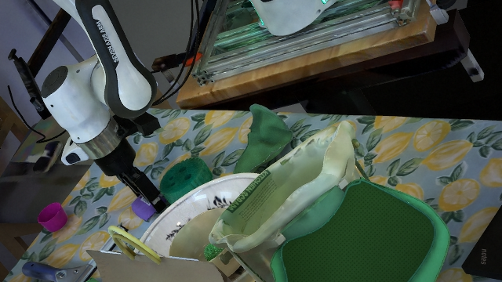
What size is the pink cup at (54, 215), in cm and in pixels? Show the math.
True span ≈ 5.4 cm
Endpoints: (44, 227), (62, 208)
Span in pixels = sqrt((62 - 44)^2 + (227 - 208)^2) = 26 px
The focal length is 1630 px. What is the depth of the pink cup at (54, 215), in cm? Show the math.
Distance from the camera = focal length * true span / span in pixels = 1630 * 5.4 / 26 = 338.5 cm
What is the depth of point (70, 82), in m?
3.02
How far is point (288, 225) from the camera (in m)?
2.53
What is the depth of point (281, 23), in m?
3.29
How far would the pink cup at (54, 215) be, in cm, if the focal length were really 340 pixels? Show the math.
Distance from the camera = focal length * true span / span in pixels = 340 * 5.4 / 26 = 70.6 cm
